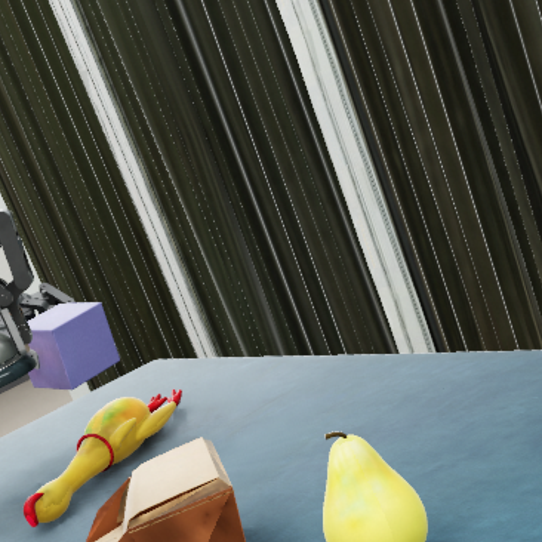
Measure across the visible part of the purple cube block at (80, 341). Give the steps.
True size ≈ 8.1 cm
Opposite edges: (38, 356), (110, 332)
Apparent size = √((110 − 38)² + (356 − 332)²) = 76 px
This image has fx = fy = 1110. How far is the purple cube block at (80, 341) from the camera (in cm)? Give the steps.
Depth = focal length × true size / apparent size = 1110 × 8.1 / 76 = 118.3 cm
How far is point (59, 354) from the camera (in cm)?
114.5
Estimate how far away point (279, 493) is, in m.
0.995
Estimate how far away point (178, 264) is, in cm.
194.7
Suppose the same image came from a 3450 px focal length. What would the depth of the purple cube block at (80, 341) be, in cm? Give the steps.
Depth = focal length × true size / apparent size = 3450 × 8.1 / 76 = 367.7 cm
